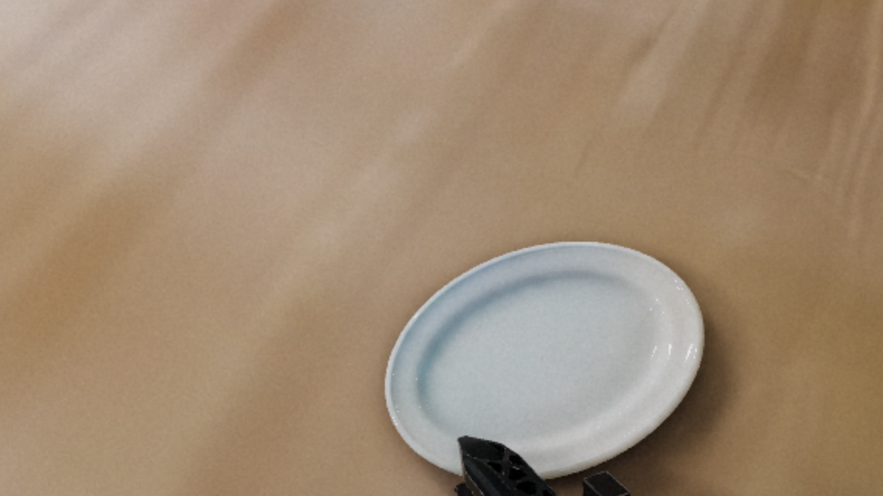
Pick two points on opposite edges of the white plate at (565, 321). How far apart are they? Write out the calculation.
Actual size: about 17.7 cm
Edge pixels: (389, 413), (699, 310)
Size in the image = sqrt((699 - 389)^2 + (413 - 310)^2) = 327 px
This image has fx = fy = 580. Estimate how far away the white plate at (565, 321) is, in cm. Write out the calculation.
Distance = focal length * actual size / size in the image = 580 * 17.7 / 327 = 31.4 cm
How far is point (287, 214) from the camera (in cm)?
42.7
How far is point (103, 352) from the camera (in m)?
0.40
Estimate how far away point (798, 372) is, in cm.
29.8
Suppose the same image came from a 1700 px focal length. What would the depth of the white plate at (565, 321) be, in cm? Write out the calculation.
Distance = focal length * actual size / size in the image = 1700 * 17.7 / 327 = 92.0 cm
